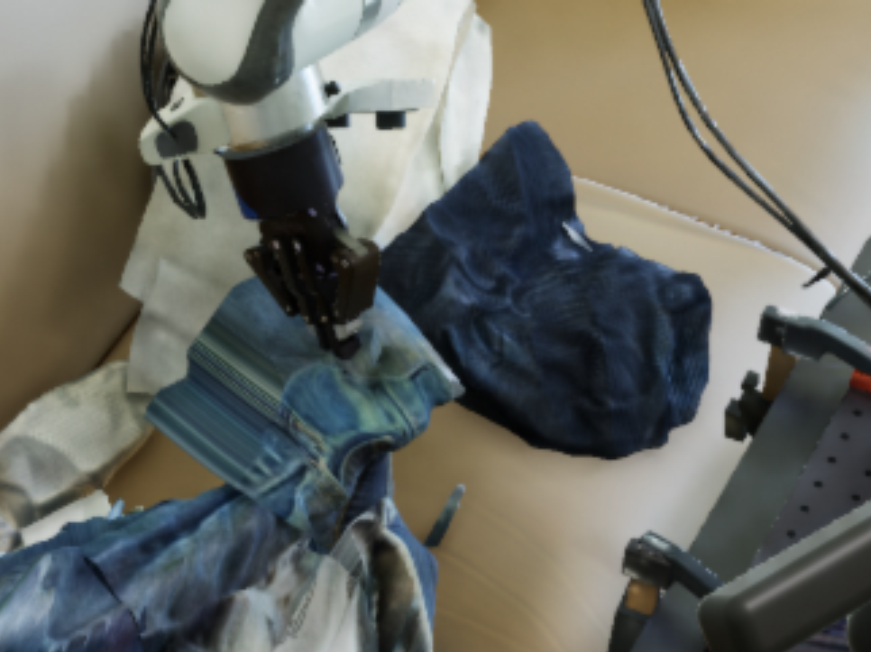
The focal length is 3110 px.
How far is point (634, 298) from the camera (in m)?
2.446
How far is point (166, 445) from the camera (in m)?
2.466
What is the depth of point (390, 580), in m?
2.192
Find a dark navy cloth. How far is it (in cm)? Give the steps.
Location: (588, 312)
Endpoints: (432, 202), (672, 429)
Size in pixels = sqrt((672 - 432)**2 + (429 - 202)**2) = 330 px
Real size ~ 26.0 cm
Distance from the camera = focal length * real size / size in pixels = 3110 * 26.0 / 330 = 245.0 cm
